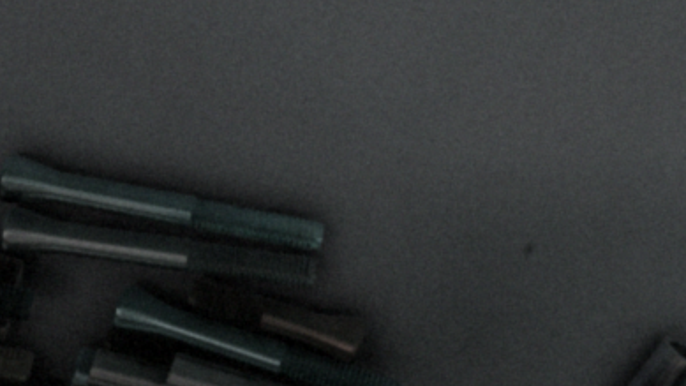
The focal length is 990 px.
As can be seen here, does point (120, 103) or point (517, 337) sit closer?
point (120, 103)

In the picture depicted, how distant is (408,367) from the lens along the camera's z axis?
0.782ft

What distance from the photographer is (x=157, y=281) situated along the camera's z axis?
9.01 inches

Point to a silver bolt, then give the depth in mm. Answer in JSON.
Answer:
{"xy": [163, 254], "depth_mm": 217}

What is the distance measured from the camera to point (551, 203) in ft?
0.722

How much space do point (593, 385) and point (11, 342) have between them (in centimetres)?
13.8

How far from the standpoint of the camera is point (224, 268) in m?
0.219

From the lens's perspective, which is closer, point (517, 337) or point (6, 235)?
point (6, 235)

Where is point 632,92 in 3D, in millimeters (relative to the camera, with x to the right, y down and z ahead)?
(62, -22, 209)

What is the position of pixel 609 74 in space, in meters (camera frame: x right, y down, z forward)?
(0.057, -0.025, 0.208)

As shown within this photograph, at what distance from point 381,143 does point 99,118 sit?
2.36 inches

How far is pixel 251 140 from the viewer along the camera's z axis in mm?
214

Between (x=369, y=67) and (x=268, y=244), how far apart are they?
1.85 inches

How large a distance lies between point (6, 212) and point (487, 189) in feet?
0.347

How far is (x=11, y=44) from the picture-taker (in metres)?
0.206

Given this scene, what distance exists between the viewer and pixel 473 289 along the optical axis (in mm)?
229

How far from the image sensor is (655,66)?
20.7 centimetres

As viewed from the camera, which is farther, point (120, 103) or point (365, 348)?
point (365, 348)
